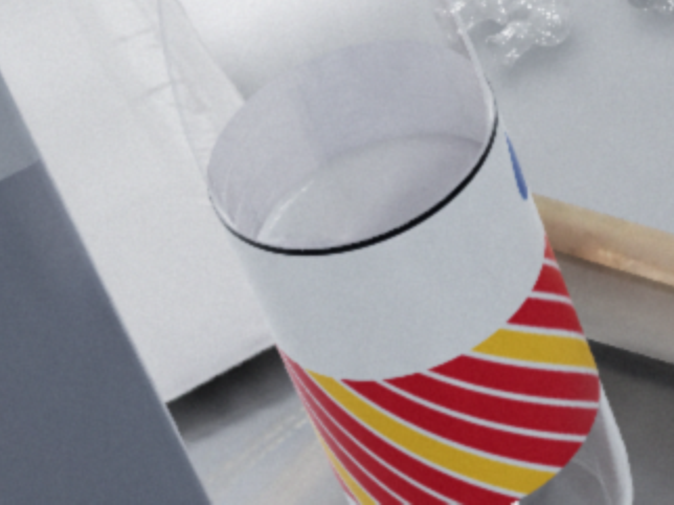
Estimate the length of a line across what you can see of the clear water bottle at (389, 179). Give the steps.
Physical size: about 6.3 cm
Endpoints: (229, 240), (508, 135)
Apparent size = sqrt((508 - 229)^2 + (240 - 135)^2) = 298 px
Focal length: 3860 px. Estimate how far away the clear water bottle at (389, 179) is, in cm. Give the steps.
Depth = focal length * physical size / apparent size = 3860 * 6.3 / 298 = 81.6 cm
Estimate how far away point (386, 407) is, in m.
0.829
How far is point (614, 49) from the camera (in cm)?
102.7
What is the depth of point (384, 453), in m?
0.840
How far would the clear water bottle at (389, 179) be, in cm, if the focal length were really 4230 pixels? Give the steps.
Depth = focal length * physical size / apparent size = 4230 * 6.3 / 298 = 89.4 cm
